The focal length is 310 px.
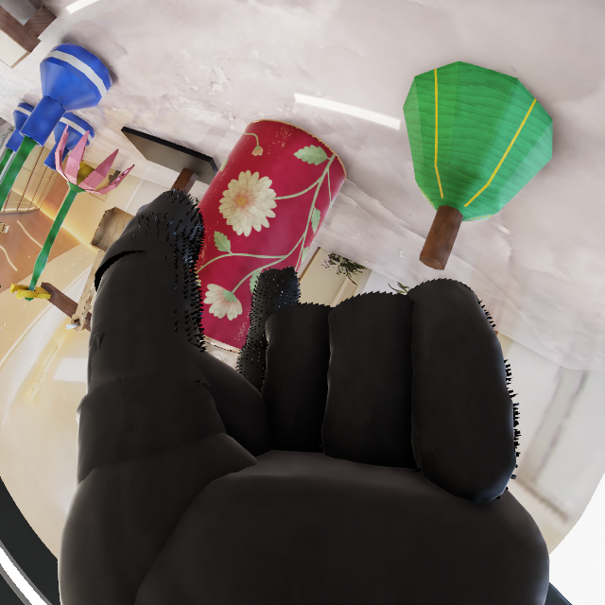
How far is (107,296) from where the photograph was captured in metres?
0.06

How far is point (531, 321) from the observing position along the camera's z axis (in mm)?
338

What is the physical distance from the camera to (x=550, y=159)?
113mm

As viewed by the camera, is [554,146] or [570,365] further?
[570,365]

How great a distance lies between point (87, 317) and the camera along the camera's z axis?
0.39m

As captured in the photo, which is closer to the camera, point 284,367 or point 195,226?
point 284,367

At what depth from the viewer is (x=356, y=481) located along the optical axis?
3.4 centimetres

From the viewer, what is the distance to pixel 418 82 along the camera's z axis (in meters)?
0.12

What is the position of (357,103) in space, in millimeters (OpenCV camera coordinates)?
(33, -120, 160)

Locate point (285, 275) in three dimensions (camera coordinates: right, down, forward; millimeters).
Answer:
(-7, -11, 131)

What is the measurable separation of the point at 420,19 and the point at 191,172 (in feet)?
1.28

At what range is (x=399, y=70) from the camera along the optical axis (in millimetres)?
120

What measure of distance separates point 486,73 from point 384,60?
51 millimetres

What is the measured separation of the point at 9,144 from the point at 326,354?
0.74 meters

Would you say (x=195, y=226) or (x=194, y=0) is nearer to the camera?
(x=195, y=226)

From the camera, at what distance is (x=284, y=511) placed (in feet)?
0.09

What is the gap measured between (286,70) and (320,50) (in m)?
0.03
